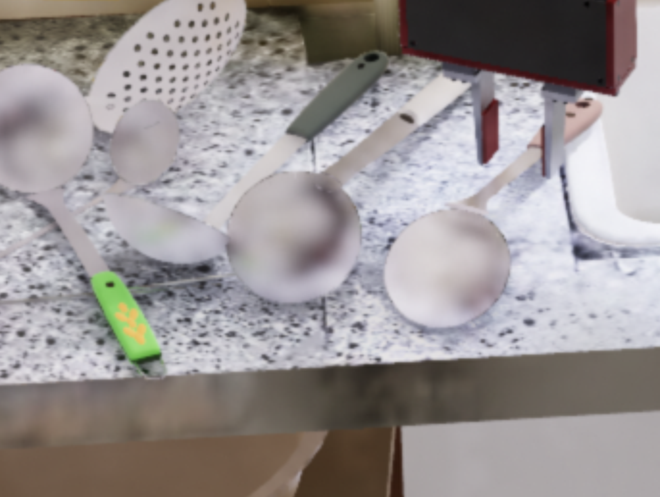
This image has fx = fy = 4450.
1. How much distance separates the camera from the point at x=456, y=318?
3.01 m
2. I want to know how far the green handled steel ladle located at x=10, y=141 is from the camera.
3.19 m
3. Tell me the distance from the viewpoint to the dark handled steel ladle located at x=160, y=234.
3.03 m
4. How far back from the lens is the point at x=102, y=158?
3.21 m
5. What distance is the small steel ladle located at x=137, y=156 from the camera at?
3.20 m
